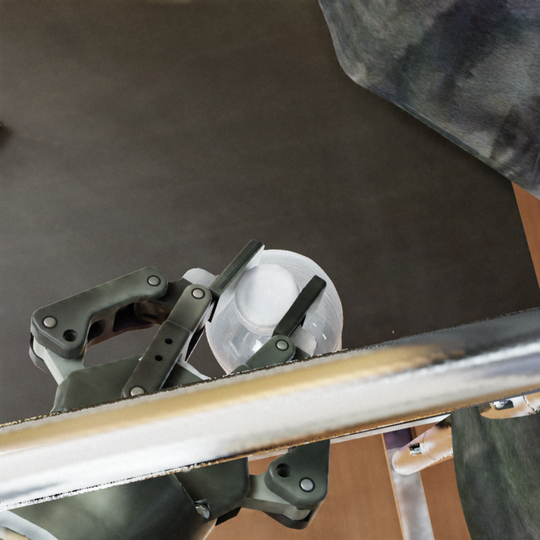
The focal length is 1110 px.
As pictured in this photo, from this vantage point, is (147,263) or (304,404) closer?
(304,404)

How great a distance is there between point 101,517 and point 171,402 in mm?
119

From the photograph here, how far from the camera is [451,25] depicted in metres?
0.524

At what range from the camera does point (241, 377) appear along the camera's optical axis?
270mm

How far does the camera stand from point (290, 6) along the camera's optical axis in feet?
2.444

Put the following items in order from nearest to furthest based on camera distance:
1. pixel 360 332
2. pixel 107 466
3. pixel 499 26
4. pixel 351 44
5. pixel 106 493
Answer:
pixel 107 466, pixel 106 493, pixel 499 26, pixel 351 44, pixel 360 332

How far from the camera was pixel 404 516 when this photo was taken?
3.265ft

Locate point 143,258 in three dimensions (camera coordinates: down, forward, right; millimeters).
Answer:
(-7, 710, -80)

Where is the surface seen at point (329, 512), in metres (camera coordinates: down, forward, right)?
(0.243, 1.116, 0.059)

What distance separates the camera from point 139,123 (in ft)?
2.395

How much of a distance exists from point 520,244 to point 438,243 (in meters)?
0.051

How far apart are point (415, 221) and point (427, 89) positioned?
11.6 cm

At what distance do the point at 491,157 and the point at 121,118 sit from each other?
243 millimetres

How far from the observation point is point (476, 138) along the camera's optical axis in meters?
0.638

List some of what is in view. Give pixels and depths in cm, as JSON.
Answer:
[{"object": "clothes rack", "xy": [313, 387], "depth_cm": 26.5}]

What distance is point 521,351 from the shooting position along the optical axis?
266 mm

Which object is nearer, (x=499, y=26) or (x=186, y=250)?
(x=499, y=26)

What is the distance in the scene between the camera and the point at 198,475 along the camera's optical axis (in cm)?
41.3
